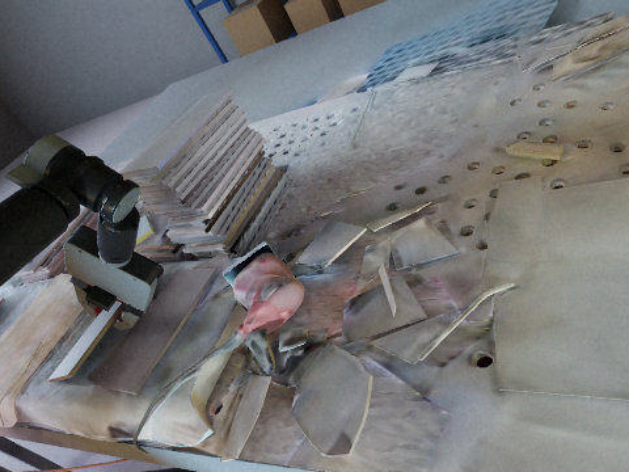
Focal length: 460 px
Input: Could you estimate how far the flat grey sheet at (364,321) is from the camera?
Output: 70.6 centimeters.
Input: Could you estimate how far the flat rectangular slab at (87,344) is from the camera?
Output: 90.8 centimeters.
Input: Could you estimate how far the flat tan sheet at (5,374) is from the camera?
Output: 103.4 centimeters.
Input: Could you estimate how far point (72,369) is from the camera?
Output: 85.6 centimeters.
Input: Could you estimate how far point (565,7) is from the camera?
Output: 121.5 centimeters.
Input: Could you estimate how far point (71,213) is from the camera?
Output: 56.3 centimeters.
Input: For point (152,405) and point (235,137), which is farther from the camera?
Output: Point (235,137).
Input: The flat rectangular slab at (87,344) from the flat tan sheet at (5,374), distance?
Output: 27.8 centimeters.
